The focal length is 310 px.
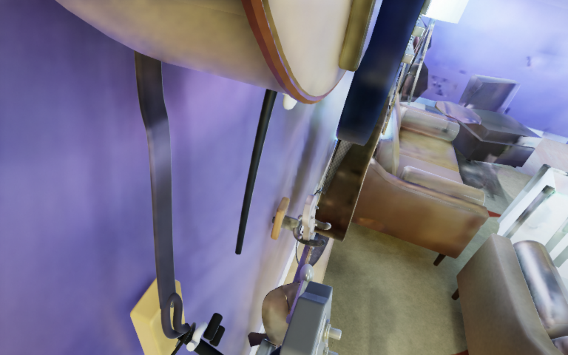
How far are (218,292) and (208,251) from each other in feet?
0.495

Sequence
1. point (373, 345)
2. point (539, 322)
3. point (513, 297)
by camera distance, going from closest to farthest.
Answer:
point (539, 322), point (513, 297), point (373, 345)

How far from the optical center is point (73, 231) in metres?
0.165

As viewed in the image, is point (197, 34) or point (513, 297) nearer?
point (197, 34)

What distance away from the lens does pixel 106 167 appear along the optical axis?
172 millimetres

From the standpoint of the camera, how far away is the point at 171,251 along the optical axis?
19.2 cm

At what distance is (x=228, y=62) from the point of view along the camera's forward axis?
7.9 cm

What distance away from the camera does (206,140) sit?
0.281 meters

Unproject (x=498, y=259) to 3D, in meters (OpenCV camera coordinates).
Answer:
(1.096, 0.418, 1.603)

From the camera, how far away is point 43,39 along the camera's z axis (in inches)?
4.65

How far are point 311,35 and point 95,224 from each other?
163mm

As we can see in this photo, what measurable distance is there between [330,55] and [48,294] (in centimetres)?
18.1

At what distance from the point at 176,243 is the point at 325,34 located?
0.249 m

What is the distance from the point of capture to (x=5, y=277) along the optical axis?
0.136 metres

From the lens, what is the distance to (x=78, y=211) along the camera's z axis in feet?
0.537

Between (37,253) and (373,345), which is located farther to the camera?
(373,345)

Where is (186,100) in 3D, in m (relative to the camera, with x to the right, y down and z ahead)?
(-0.071, -0.056, 0.228)

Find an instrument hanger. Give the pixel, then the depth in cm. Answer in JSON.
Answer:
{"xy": [282, 222], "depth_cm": 75.3}
